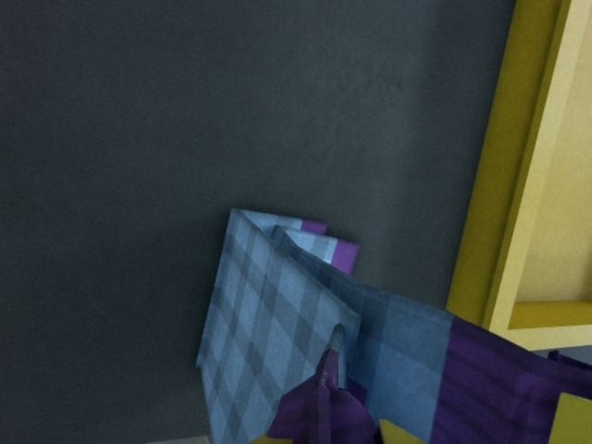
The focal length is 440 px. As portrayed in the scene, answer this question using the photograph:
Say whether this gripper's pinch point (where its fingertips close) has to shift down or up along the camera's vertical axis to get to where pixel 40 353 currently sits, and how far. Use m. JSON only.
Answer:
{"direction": "down", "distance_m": 0.029}

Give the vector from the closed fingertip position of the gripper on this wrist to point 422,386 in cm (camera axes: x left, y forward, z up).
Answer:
(-2.9, 3.4, 0.5)

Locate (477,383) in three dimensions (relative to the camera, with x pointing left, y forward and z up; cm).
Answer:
(-4.9, 11.7, -4.3)

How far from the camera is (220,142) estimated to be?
29.9 centimetres

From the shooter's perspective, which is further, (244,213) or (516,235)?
(516,235)

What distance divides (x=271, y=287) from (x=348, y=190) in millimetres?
148

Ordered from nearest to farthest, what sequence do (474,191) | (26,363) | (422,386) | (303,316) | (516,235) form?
(422,386) → (303,316) → (26,363) → (516,235) → (474,191)

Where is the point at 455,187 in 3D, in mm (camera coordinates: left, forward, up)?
(-145, 396, 32)

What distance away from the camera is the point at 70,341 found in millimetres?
288

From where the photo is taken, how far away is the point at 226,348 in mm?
279

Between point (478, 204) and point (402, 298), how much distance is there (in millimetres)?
279

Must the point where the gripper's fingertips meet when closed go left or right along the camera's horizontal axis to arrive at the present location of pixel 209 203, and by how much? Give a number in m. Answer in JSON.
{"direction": "left", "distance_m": 0.071}

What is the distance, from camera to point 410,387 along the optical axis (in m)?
0.140

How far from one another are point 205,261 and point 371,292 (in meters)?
0.174

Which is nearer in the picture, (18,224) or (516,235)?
(18,224)

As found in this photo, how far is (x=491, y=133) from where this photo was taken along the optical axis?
15.32 inches

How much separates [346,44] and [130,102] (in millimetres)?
159

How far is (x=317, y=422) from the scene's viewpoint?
0.282 ft

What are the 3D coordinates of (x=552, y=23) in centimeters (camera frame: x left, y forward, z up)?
(-20.2, 34.3, 15.6)

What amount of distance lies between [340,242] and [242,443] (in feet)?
0.554

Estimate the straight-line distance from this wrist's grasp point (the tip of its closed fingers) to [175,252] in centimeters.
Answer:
22.6

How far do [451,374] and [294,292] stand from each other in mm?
88

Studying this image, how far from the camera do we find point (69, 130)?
260 mm

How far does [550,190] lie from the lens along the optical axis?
44.3 cm

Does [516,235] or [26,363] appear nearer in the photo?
[26,363]

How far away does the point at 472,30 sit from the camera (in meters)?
0.364

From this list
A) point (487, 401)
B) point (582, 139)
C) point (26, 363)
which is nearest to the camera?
point (487, 401)
